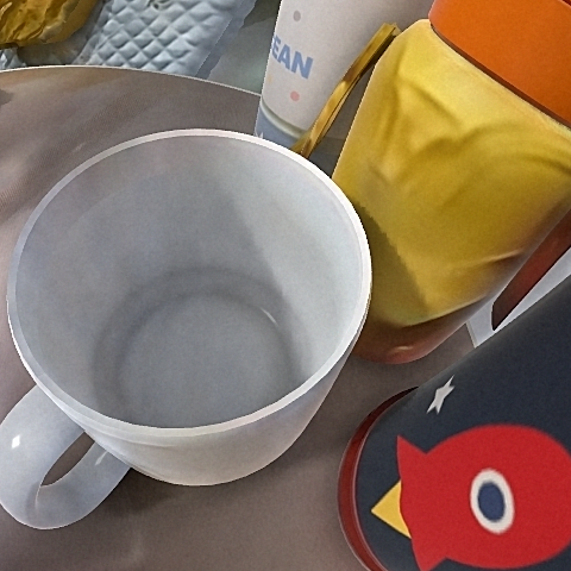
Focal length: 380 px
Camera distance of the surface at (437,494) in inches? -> 2.7
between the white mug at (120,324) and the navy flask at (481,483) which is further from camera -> white mug
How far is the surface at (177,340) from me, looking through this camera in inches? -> 5.7
